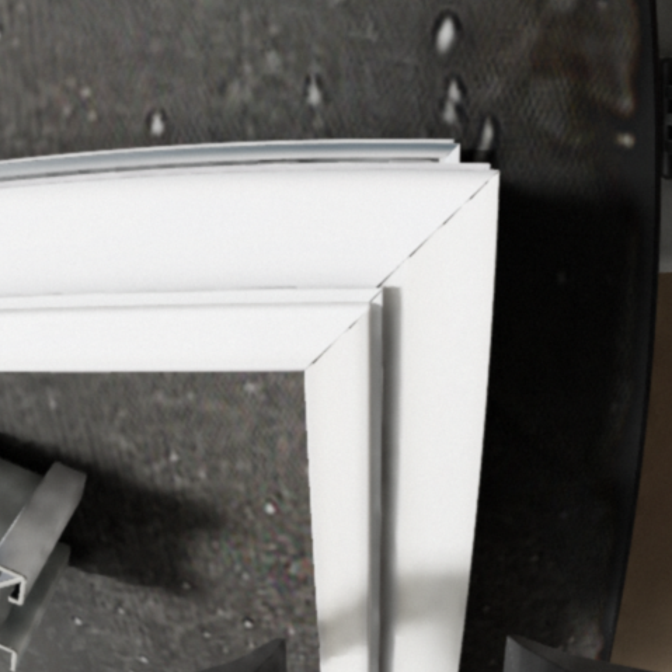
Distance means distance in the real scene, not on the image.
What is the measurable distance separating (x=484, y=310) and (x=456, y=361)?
0.040 ft

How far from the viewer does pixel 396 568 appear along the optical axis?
6.34 inches

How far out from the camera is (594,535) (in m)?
0.237

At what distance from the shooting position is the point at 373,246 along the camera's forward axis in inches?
5.22

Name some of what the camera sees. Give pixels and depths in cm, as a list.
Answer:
- grey corner connector [18, 542]: 18.8 cm
- white frame profile [306, 292]: 13.2 cm

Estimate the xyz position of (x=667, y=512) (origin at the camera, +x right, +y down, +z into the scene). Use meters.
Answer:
(0.689, 0.368, 1.302)

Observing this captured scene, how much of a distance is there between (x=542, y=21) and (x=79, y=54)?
13.2 centimetres

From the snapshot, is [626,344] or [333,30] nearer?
[333,30]

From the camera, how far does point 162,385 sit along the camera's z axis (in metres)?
0.218

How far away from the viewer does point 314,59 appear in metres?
0.181

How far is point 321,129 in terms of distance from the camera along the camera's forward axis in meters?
0.188

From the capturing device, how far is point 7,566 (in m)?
0.178

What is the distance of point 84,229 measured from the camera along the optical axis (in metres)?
0.132

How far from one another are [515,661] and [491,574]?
0.272ft

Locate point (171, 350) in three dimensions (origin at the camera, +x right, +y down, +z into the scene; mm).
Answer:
(-32, 3, 133)

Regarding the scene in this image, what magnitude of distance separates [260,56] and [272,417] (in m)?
0.111

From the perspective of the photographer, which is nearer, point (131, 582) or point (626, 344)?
point (626, 344)
